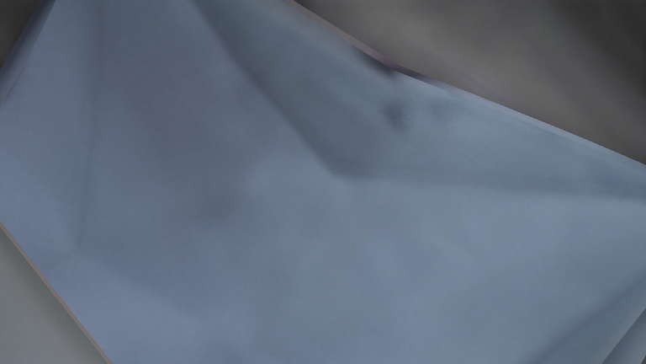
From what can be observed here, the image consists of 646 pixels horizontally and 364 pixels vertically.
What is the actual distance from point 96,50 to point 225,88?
3.9cm

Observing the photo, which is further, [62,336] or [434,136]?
[434,136]

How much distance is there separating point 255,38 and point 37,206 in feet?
0.28

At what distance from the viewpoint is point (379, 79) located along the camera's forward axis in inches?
29.52

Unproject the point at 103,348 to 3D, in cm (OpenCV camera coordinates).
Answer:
(-6.1, 4.6, 71.6)

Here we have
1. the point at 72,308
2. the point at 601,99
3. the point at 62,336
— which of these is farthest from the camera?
the point at 601,99

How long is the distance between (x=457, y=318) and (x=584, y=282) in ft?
0.12

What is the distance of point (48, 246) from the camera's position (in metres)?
0.72

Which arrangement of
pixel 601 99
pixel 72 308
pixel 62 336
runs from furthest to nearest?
pixel 601 99
pixel 72 308
pixel 62 336

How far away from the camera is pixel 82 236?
732 millimetres

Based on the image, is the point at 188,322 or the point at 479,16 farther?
the point at 479,16

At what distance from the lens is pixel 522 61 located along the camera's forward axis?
0.78 metres

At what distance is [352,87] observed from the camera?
75.1cm

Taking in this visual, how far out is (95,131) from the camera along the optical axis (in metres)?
0.74

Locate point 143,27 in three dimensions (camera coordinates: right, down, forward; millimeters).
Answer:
(-53, -45, 753)

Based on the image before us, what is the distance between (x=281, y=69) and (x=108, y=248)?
7.5 cm

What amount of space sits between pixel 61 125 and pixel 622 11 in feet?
0.59

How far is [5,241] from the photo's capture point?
50.3 cm

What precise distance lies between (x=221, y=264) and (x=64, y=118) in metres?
0.06

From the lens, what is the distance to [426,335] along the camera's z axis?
0.73 m

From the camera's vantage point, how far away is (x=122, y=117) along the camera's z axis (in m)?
0.74

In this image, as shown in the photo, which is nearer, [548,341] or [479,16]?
[548,341]

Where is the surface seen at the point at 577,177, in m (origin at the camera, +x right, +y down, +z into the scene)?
(0.074, -0.001, 0.744)
